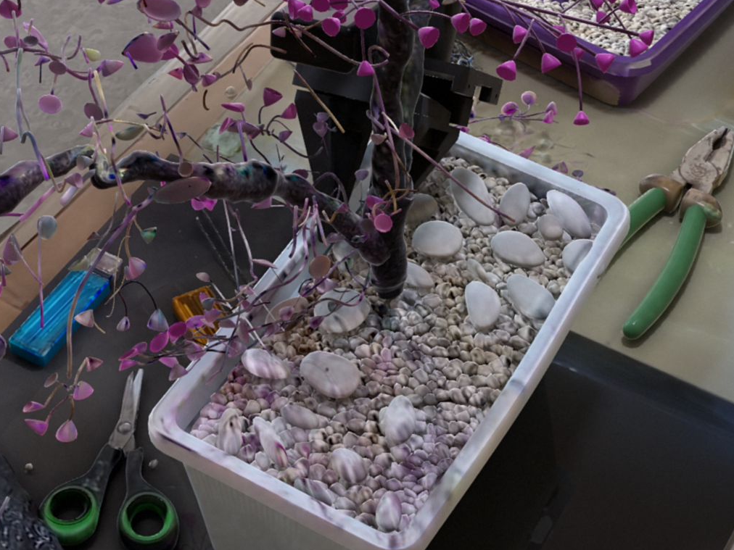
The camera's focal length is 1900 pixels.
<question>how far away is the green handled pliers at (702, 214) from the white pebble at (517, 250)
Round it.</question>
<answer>Looks like 21 centimetres.</answer>
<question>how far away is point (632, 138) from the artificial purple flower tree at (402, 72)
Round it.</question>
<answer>Looks like 37 centimetres.</answer>
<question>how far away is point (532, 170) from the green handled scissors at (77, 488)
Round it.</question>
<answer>Looks like 29 centimetres.</answer>
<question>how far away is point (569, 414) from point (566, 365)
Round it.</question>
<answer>Looks like 3 centimetres.</answer>
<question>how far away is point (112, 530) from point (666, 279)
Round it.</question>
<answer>Looks like 35 centimetres.</answer>
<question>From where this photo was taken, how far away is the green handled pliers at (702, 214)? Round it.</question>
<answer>I'd say 114 centimetres.</answer>
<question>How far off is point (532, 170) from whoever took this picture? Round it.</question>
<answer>Around 101 centimetres.</answer>
